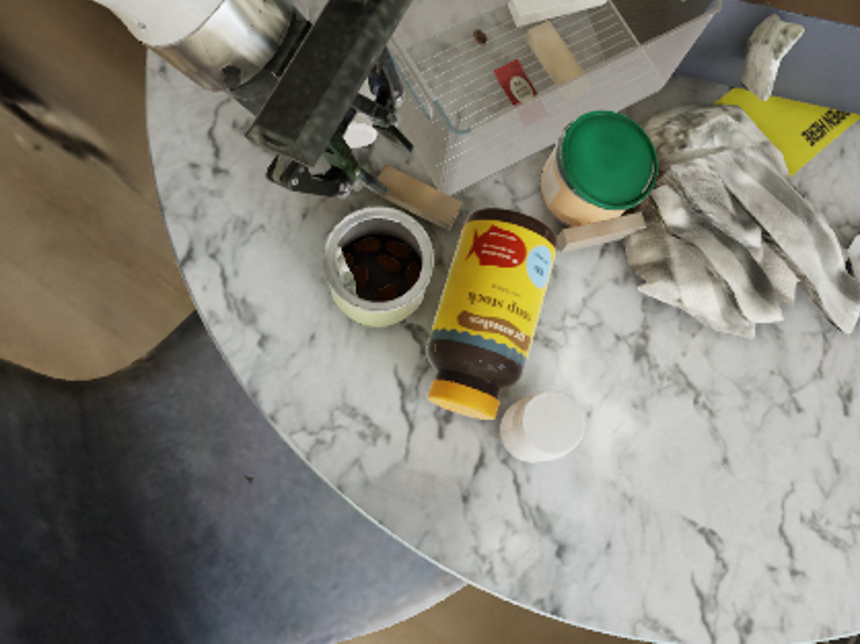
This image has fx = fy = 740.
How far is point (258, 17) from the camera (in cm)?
43.5
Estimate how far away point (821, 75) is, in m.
0.677
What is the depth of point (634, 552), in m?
0.611
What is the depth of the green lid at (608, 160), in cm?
61.3
